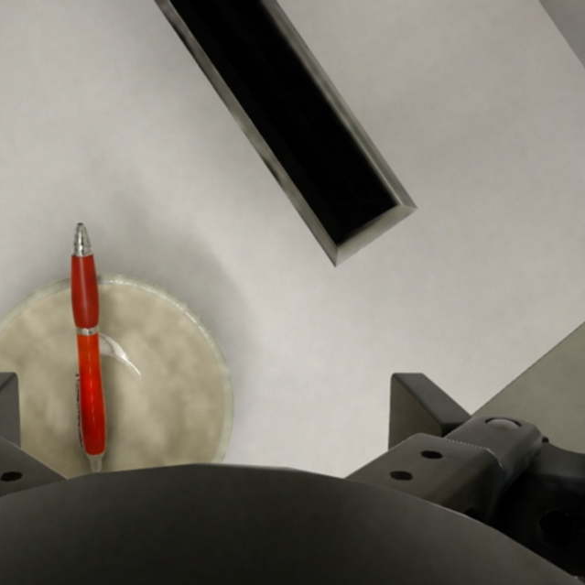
**Question:** Compute the distance along the gripper's forward axis from the finger tips to the red pen at [87, 306].
**Answer:** 16.3 centimeters.

**Question:** Would you say the red pen at [87, 306] is left or right of the gripper?
**Answer:** Left.

**Question:** Fingertips to pixel [152, 361], what's the distance?
**Answer:** 22.4 centimeters.

**Question:** Along the approach axis only, how far from the fingertips to pixel [393, 308]?
**Answer:** 27.0 centimeters.

**Question:** How much farther forward along the tool axis is pixel [300, 357] than the fingertips?
**Answer:** 24.9 centimeters.

**Question:** Could you work out how far sideways the hand must move to line up with pixel [393, 308]?
**Answer:** Right by 11.9 centimeters.

